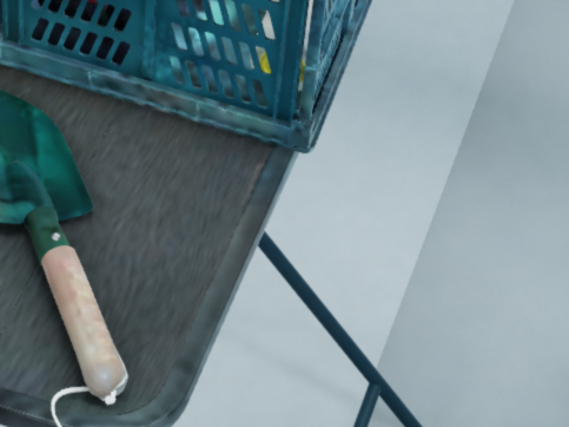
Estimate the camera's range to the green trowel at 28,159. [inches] 46.8
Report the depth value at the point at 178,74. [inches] 48.9
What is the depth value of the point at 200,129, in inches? 48.1
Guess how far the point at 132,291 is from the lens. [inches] 45.0
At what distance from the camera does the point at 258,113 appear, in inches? 47.6
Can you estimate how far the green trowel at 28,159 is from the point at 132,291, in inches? 4.0
